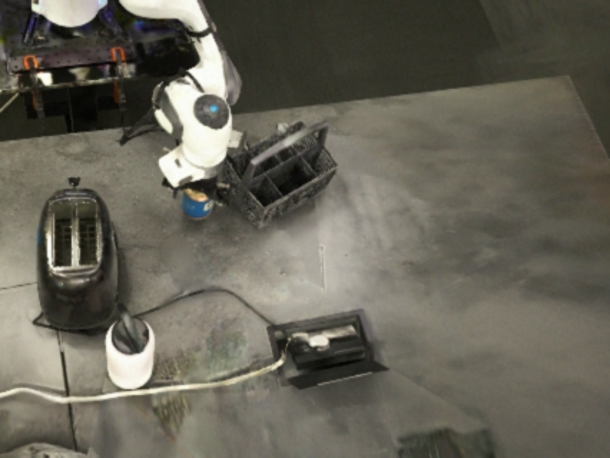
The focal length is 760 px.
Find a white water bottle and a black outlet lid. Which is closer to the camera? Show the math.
White water bottle: pixel (135, 364), depth ≈ 140.5 cm
Black outlet lid: pixel (312, 381), depth ≈ 157.8 cm
Depths: 140.5 < 157.8
Closer to the camera: white water bottle
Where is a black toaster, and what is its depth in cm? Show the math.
Location: (65, 292)
Edge pixels: (77, 176), (77, 328)
Span in pixels = 328 − 176 = 152 px
Physical span ≈ 31.8 cm
Distance = focal length × physical span / span in pixels = 760 × 31.8 / 152 = 159.0 cm
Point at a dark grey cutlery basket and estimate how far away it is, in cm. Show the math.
Location: (304, 178)
Edge pixels: (267, 137), (303, 204)
Span in pixels = √((303 − 267)² + (204 − 137)²) = 76 px
Physical span ≈ 18.2 cm
Distance = focal length × physical span / span in pixels = 760 × 18.2 / 76 = 182.0 cm
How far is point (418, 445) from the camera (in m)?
1.601
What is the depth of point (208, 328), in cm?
165.2
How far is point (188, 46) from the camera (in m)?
1.977
